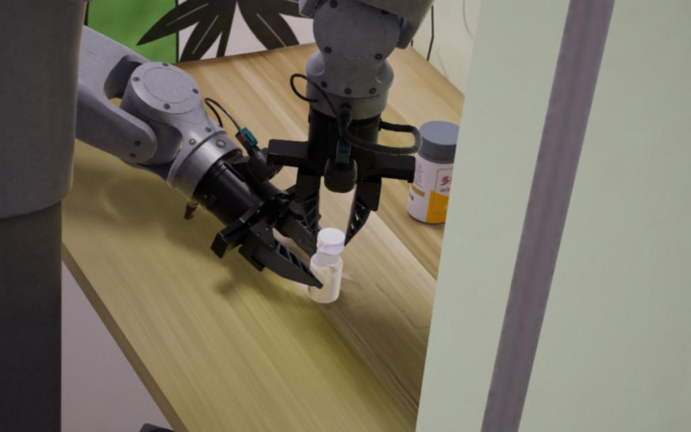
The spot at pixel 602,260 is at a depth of nine hundred fifty-seven millimetres.
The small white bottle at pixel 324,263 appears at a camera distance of one thousand five hundred sixteen millimetres.
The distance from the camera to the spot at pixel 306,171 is one thousand four hundred forty-five millimetres.
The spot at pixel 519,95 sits eight hundred forty-three millimetres from the camera.
